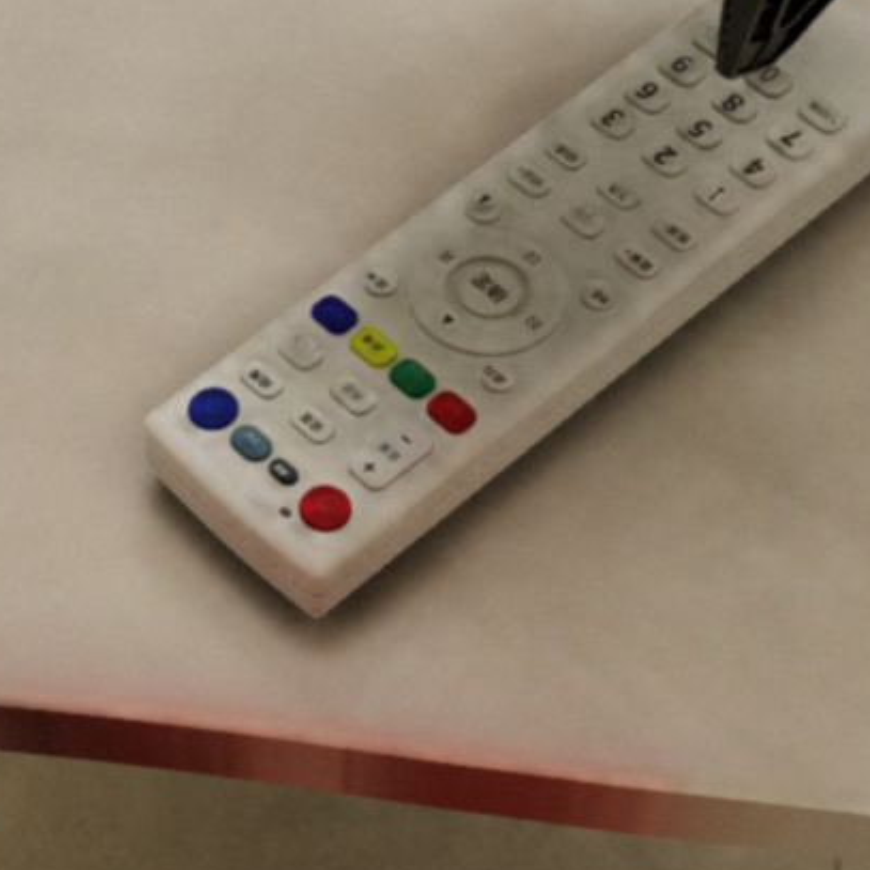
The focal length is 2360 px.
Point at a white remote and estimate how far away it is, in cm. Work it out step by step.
Location: (484, 276)
Edges: (469, 175), (626, 369)
Size in the image = √((626 - 469)² + (369 - 175)²) = 250 px
Actual size ≈ 5.0 cm
Depth = focal length · actual size / size in the image = 2360 · 5.0 / 250 = 47.2 cm
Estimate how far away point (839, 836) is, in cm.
41.2
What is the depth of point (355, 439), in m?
0.428
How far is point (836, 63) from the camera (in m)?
0.477
